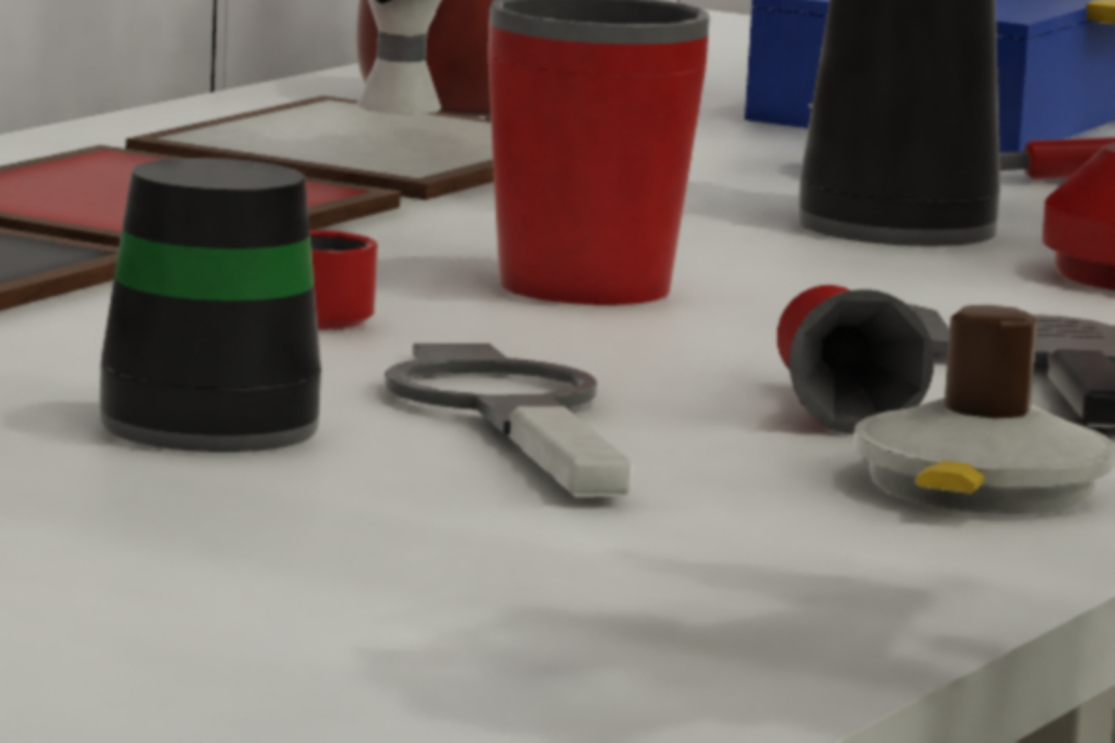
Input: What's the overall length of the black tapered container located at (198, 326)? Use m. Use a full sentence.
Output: The longest visible dimension of the black tapered container located at (198, 326) is 0.09 m.
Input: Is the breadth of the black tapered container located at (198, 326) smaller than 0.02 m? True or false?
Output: false
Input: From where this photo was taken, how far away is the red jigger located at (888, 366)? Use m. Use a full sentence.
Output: In this image, the depth of the red jigger located at (888, 366) is roughly 1.30 m.
